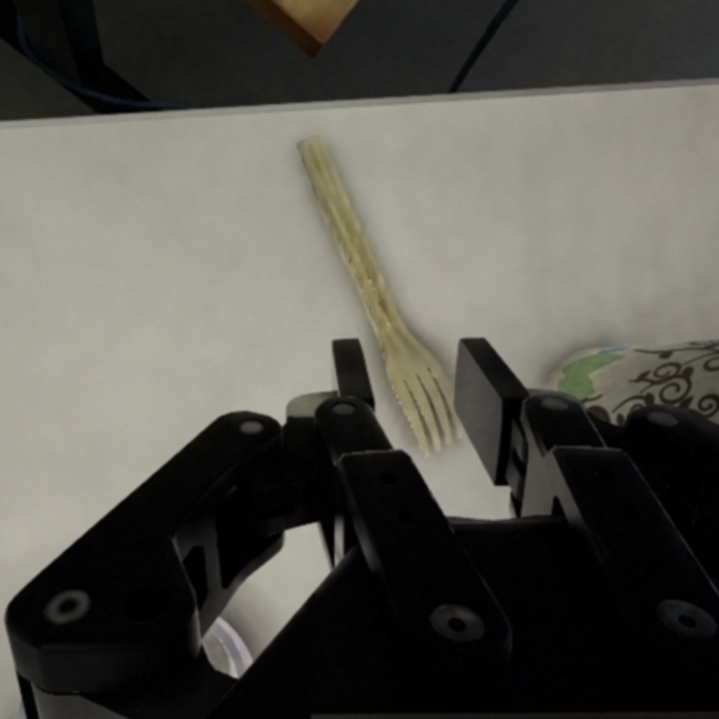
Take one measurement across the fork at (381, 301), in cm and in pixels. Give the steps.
True size ≈ 14.7 cm
Edges: (306, 138), (448, 445)
Size in the image = √((448 - 306)² + (445 - 138)²) = 338 px
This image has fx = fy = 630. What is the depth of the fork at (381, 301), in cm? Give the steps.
Distance from the camera = focal length · true size / size in the image = 630 · 14.7 / 338 = 27.4 cm
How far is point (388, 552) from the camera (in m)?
0.079
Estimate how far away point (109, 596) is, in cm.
7.9
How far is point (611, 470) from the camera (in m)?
0.096
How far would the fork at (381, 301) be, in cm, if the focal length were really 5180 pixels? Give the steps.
Distance from the camera = focal length · true size / size in the image = 5180 · 14.7 / 338 = 225.3 cm
